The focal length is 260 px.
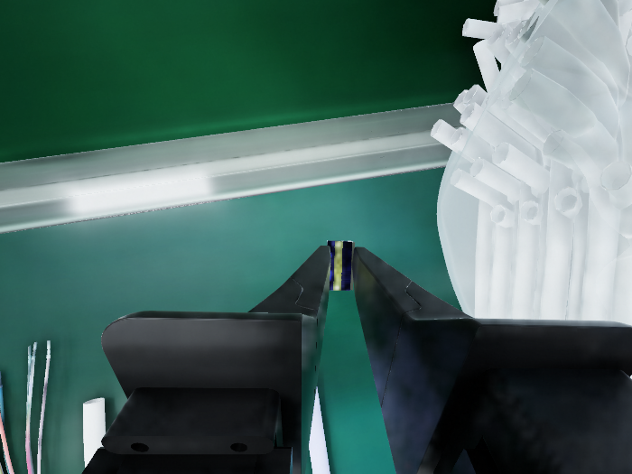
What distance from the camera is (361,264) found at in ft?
0.302

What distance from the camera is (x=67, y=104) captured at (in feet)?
0.667

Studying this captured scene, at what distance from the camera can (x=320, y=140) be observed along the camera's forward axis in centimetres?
19.4

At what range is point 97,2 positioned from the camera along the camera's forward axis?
0.686ft

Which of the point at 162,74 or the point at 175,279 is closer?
the point at 175,279

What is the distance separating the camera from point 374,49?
211 millimetres

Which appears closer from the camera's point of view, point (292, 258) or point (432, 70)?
point (292, 258)

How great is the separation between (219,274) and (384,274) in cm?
13.9

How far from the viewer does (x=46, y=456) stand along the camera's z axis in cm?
17.7

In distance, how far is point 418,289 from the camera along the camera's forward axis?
7.1cm

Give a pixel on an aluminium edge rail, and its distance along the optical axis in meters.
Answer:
(280,149), 0.193 meters

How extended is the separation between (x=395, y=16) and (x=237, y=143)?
0.543ft

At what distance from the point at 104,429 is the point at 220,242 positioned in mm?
140

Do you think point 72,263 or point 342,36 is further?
point 342,36

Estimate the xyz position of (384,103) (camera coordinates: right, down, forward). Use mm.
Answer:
(55, -106, 208)

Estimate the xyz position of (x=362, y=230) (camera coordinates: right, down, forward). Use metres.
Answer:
(0.035, -0.004, 0.191)

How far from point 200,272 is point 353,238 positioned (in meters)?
0.111

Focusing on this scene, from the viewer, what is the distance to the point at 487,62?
18.6 centimetres
